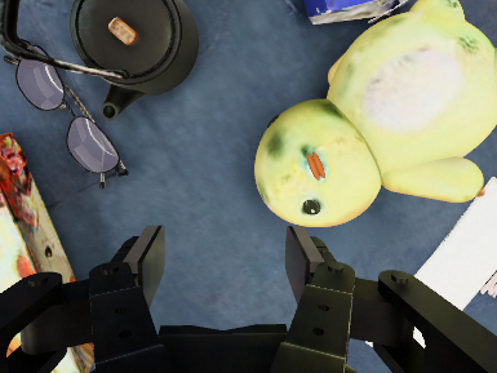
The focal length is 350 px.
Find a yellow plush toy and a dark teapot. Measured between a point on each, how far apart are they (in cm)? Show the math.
Yellow plush toy: pixel (318, 177), depth ~ 23.1 cm
Dark teapot: pixel (7, 12), depth ~ 22.1 cm
Offset across the image ~ 22.6 cm
Depth offset = 23.1 - 22.1 = 1.0 cm
Straight-line distance = sqrt(offset across the image**2 + depth offset**2) = sqrt(22.6**2 + 1.0**2) = 22.6 cm
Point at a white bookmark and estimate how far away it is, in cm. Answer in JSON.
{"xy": [462, 265], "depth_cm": 35.8}
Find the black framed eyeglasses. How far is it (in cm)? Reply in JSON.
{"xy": [85, 133], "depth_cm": 29.5}
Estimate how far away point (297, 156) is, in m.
0.239
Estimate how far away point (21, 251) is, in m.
0.278
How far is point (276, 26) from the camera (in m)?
0.309
